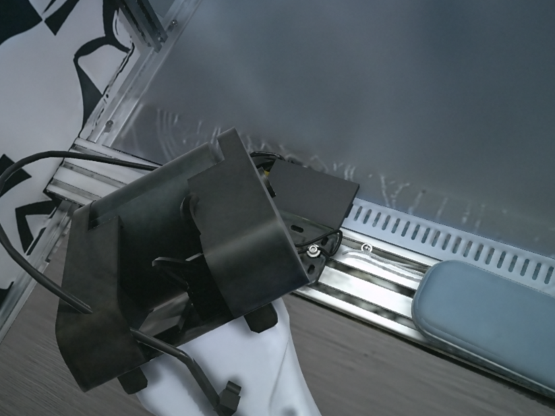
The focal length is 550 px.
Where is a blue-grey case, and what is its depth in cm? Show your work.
Position in the image: (522, 321)
Edges: (488, 367), (526, 285)
Span in pixels = √((526 − 488)² + (367 − 285)²) = 90 px
True span ≈ 8.4 cm
Depth = focal length × true span ÷ span in pixels = 550 × 8.4 ÷ 90 = 51.3 cm
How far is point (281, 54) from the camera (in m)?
0.753
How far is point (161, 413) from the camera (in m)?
0.201
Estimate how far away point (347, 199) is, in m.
0.628
